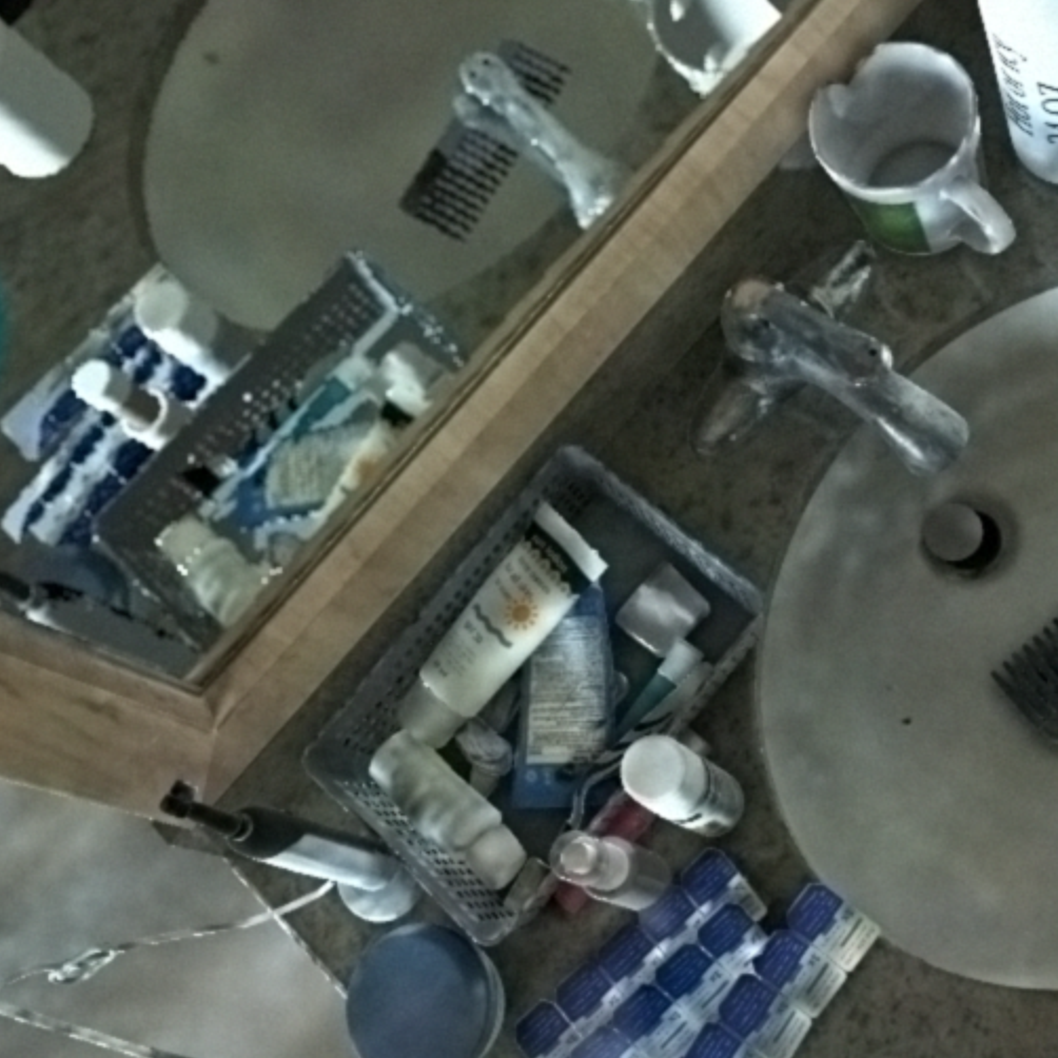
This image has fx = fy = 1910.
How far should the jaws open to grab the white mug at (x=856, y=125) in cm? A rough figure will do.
8 cm
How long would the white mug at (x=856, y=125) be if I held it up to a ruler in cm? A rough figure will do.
13 cm
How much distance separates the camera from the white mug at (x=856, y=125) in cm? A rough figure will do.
110 cm
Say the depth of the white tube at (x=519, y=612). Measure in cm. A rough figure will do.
105 cm
